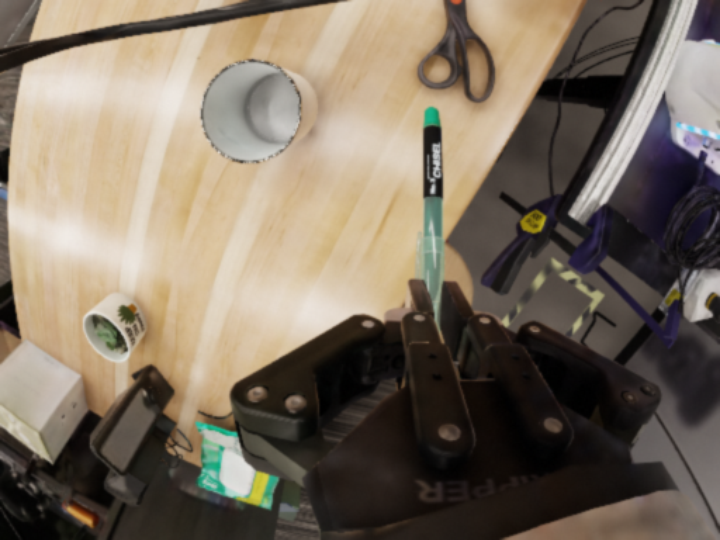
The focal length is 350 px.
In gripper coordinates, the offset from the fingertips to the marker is 0.004m to the right, 0.069m up and 0.037m forward.
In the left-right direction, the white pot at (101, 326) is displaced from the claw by 0.372m to the left.
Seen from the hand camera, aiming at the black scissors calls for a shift up.
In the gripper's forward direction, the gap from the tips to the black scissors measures 0.162m.
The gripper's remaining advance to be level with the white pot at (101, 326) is 0.152m.
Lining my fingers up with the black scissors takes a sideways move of 0.043m to the right.
